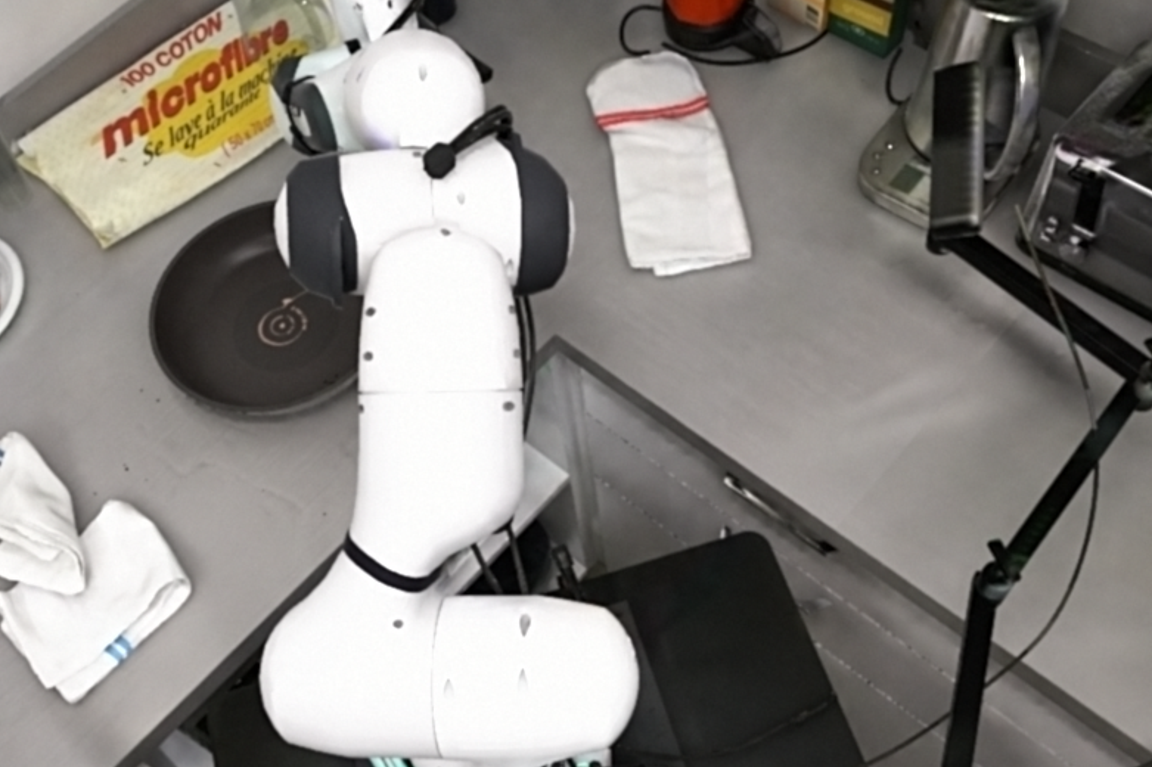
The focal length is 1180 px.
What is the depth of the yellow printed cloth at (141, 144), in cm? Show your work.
Physical span ≈ 33.5 cm
Edges: (63, 197), (259, 66)
Span in the image = √((259 − 63)² + (197 − 66)²) = 236 px
Distance = focal length × physical span / span in the image = 1180 × 33.5 / 236 = 167.5 cm
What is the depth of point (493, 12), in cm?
170.3
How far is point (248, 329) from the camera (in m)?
1.48
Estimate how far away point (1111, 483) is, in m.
1.24
